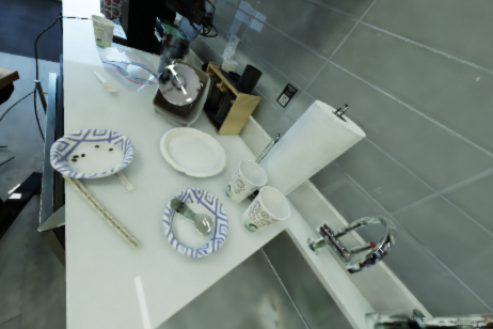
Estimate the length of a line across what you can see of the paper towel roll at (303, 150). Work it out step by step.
Actual size: about 12.6 cm
Edges: (288, 130), (318, 170)
Size in pixels = sqrt((318 - 288)^2 + (170 - 130)^2) = 50 px
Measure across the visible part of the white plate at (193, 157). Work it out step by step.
Actual size: about 22.3 cm
Edges: (161, 137), (224, 166)
Size in pixels = sqrt((224 - 161)^2 + (166 - 137)^2) = 69 px
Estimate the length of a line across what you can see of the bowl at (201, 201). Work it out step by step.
Actual size: about 14.7 cm
Edges: (195, 188), (195, 257)
Size in pixels = 257 - 188 = 69 px
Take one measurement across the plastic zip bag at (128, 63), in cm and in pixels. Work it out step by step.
Actual size: about 14.3 cm
Edges: (115, 79), (138, 52)
Size in pixels = sqrt((138 - 115)^2 + (79 - 52)^2) = 35 px
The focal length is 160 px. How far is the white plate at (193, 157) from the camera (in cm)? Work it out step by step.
Distance = focal length * actual size / size in pixels = 160 * 22.3 / 69 = 51.7 cm
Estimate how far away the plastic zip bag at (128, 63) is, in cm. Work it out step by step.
Distance = focal length * actual size / size in pixels = 160 * 14.3 / 35 = 65.4 cm
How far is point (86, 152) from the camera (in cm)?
39.3
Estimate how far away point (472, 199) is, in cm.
32.4
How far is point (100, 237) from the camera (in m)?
0.30
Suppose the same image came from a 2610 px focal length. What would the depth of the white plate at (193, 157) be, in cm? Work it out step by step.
Distance = focal length * actual size / size in pixels = 2610 * 22.3 / 69 = 843.5 cm
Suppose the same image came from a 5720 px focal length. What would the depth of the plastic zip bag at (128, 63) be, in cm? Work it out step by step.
Distance = focal length * actual size / size in pixels = 5720 * 14.3 / 35 = 2337.0 cm
